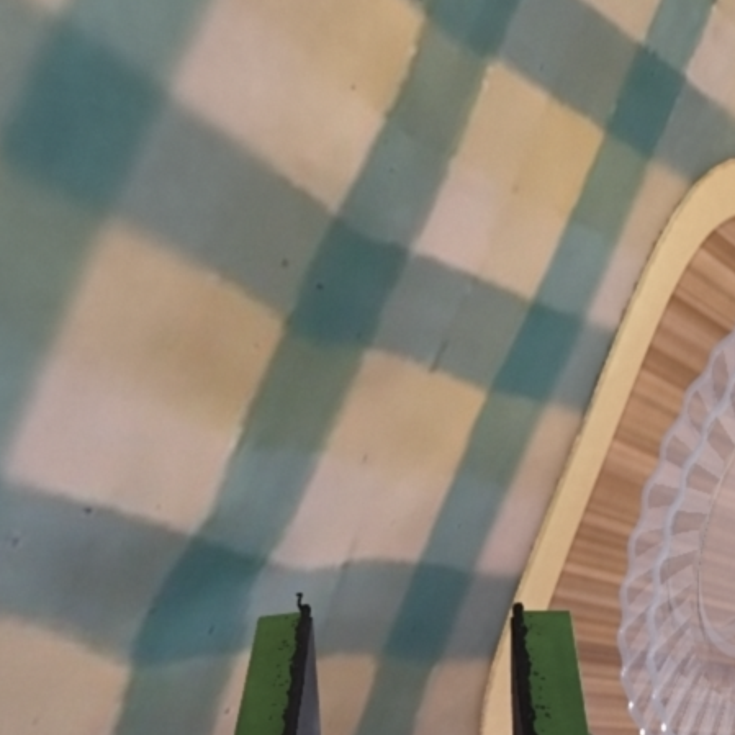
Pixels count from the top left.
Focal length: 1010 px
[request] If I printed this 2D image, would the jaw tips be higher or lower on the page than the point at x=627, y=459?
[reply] Lower.
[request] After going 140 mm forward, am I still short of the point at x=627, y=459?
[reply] Yes.
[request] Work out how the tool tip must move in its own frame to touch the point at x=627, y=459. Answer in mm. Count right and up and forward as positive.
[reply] +79, -76, +223
